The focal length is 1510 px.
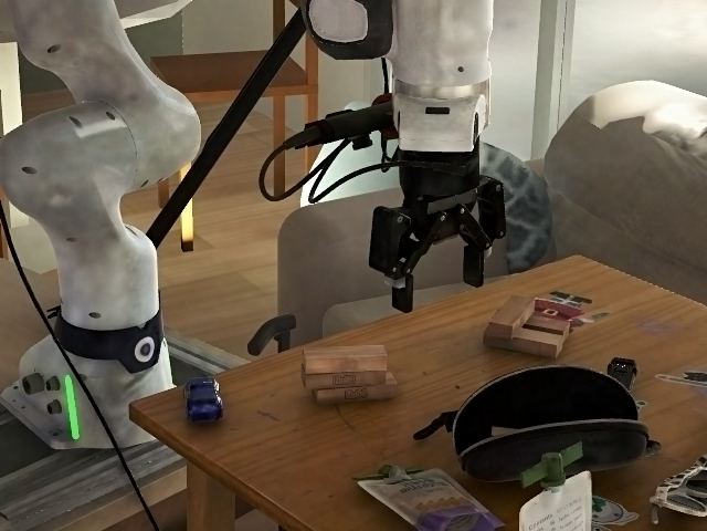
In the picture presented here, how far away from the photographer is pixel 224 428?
1.338 m

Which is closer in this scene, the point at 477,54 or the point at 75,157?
the point at 477,54

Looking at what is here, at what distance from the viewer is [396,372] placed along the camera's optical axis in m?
1.450

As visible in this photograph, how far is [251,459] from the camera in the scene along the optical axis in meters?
1.289

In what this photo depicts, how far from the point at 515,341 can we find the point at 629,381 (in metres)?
0.138

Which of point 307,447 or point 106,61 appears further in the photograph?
point 106,61

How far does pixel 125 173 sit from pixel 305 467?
1.553 feet

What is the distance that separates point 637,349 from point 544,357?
100 mm

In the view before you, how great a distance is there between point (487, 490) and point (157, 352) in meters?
0.584

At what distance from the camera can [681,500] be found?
122.6cm

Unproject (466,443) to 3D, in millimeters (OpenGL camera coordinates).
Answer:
(97, -151, -1289)

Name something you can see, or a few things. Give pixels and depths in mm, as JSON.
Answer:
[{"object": "blue toy car", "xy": [206, 396], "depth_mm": 1346}, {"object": "white sunglasses", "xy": [683, 482], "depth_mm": 1259}, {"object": "wooden block", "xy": [348, 355], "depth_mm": 1379}, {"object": "package", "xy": [443, 497], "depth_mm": 1193}]

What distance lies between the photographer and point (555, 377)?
130.5 centimetres

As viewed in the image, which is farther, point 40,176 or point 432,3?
point 40,176

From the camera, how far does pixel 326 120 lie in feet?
4.492

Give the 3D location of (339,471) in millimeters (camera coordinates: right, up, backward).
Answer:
(-12, -174, -1273)

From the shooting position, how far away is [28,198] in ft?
5.109

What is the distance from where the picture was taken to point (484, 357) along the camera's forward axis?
1.483 metres
